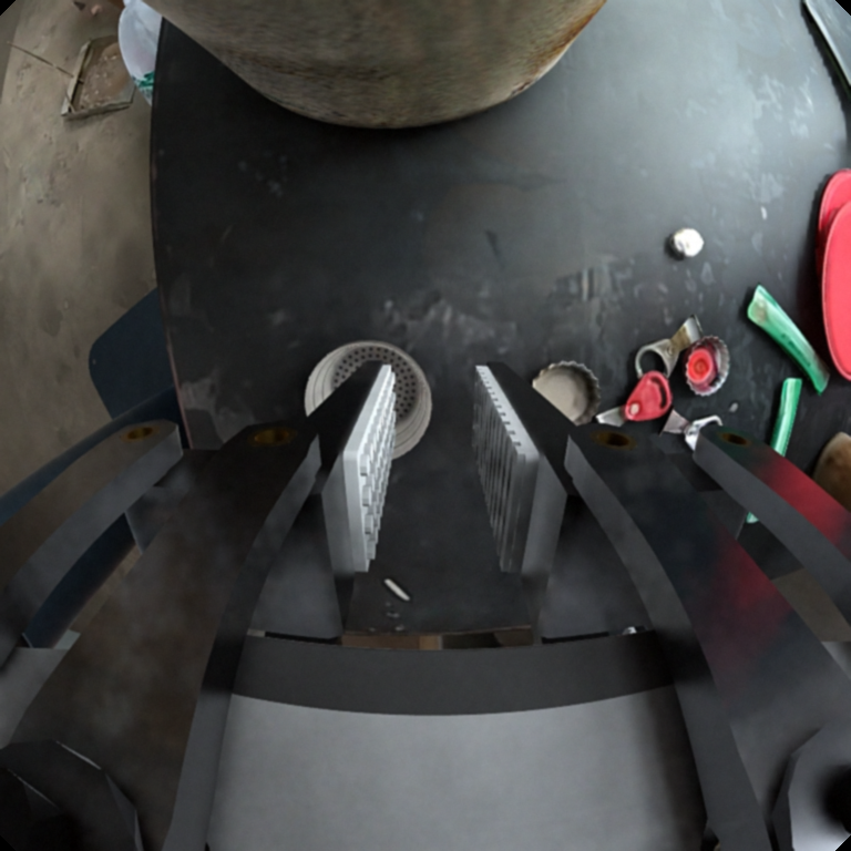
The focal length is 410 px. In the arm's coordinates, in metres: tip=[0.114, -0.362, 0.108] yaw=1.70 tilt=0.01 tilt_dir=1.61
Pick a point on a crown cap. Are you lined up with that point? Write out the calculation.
Crown cap: at (704, 367)
Going straight down, the gripper lands at: (431, 368)
Offset right in the image ≈ 0.116 m
Offset up in the image ≈ 0.006 m
Image right, in the arm's axes = (cos(yaw), sin(yaw)) = (cos(1.70), sin(1.70)) = (-0.129, 0.992)
Image up, in the arm's axes = (-sin(yaw), cos(yaw)) = (-0.992, -0.129)
Move = offset right × image right + offset up × image up = 0.116 × (-0.129, 0.992) + 0.006 × (-0.992, -0.129) = (-0.021, 0.114) m
New position = tip + move = (0.114, -0.362) + (-0.021, 0.114) = (0.093, -0.248) m
Length of the move = √((-0.021)² + 0.114²) = 0.116 m
Lined up (within 0.02 m)? 0.116 ≥ 0.02, so no
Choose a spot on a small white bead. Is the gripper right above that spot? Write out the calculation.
Small white bead: at (688, 239)
Going straight down, the gripper lands at: (431, 368)
Offset right in the image ≈ 0.097 m
Offset up in the image ≈ 0.058 m
Image right, in the arm's axes = (cos(yaw), sin(yaw)) = (cos(1.70), sin(1.70)) = (-0.129, 0.992)
Image up, in the arm's axes = (-sin(yaw), cos(yaw)) = (-0.992, -0.129)
Move = offset right × image right + offset up × image up = 0.097 × (-0.129, 0.992) + 0.058 × (-0.992, -0.129) = (-0.070, 0.089) m
New position = tip + move = (0.114, -0.362) + (-0.070, 0.089) = (0.044, -0.273) m
Length of the move = √((-0.070)² + 0.089²) = 0.113 m
Lined up (within 0.02 m)? 0.113 ≥ 0.02, so no
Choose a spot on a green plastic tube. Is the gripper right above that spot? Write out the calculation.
Green plastic tube: at (780, 325)
Going straight down, the gripper lands at: (431, 368)
Offset right in the image ≈ 0.155 m
Offset up in the image ≈ 0.031 m
Image right, in the arm's axes = (cos(yaw), sin(yaw)) = (cos(1.70), sin(1.70)) = (-0.129, 0.992)
Image up, in the arm's axes = (-sin(yaw), cos(yaw)) = (-0.992, -0.129)
Move = offset right × image right + offset up × image up = 0.155 × (-0.129, 0.992) + 0.031 × (-0.992, -0.129) = (-0.051, 0.150) m
New position = tip + move = (0.114, -0.362) + (-0.051, 0.150) = (0.063, -0.212) m
Length of the move = √((-0.051)² + 0.150²) = 0.158 m
Lined up (within 0.02 m)? 0.158 ≥ 0.02, so no
